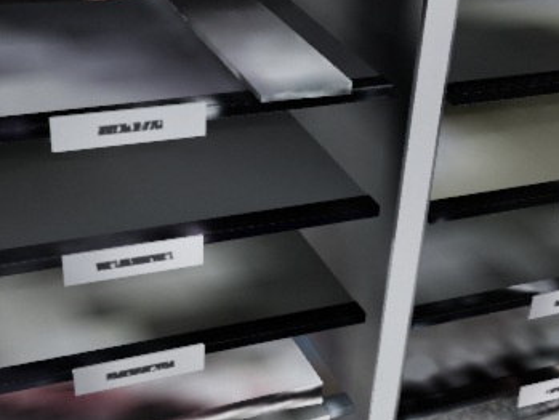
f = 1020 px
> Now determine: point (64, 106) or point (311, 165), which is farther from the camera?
Point (311, 165).
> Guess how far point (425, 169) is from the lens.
480 mm.
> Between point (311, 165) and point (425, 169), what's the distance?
76 mm.
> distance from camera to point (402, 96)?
464 mm.
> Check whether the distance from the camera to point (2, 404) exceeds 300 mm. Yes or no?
Yes.
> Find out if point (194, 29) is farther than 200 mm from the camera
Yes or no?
Yes.
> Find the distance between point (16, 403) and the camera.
513 mm.
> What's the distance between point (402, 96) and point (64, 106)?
149 mm.
